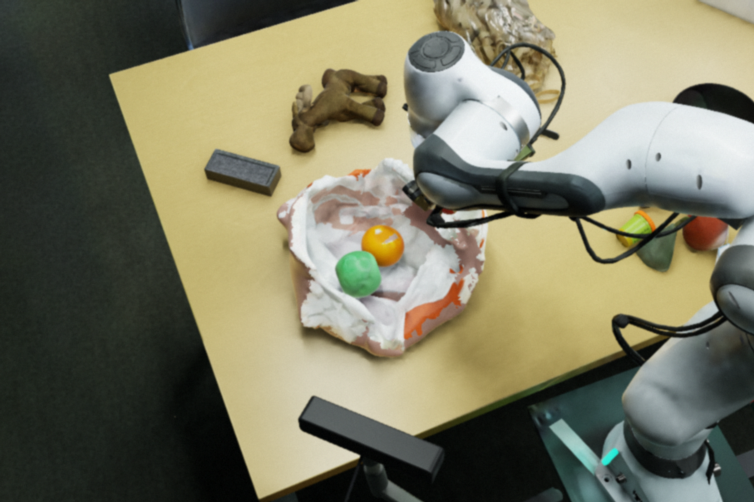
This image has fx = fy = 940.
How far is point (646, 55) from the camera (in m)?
1.872
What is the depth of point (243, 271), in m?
1.603
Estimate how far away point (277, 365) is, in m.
1.514
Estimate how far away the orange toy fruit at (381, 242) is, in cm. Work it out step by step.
Actual size ≈ 7.4 cm
Edges: (367, 229), (399, 259)
Size in the image = √((399 − 367)² + (259 − 229)²) = 44 px
Depth = focal length × actual size ÷ size in the image = 940 × 7.4 ÷ 44 = 158.1 cm
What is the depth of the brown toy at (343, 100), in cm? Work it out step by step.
Actual size ≈ 19.9 cm
Edges: (291, 120), (387, 84)
Size in the image = √((387 − 291)² + (120 − 84)²) = 103 px
Depth = focal length × actual size ÷ size in the image = 940 × 19.9 ÷ 103 = 181.6 cm
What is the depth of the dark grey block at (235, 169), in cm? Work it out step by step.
Actual size ≈ 13.0 cm
Edges: (207, 162), (278, 182)
Size in the image = √((278 − 207)² + (182 − 162)²) = 74 px
Depth = focal length × actual size ÷ size in the image = 940 × 13.0 ÷ 74 = 165.1 cm
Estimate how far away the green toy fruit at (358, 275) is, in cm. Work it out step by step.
Actual size ≈ 7.7 cm
Edges: (350, 251), (365, 296)
Size in the image = √((365 − 350)² + (296 − 251)²) = 47 px
Depth = focal length × actual size ÷ size in the image = 940 × 7.7 ÷ 47 = 154.0 cm
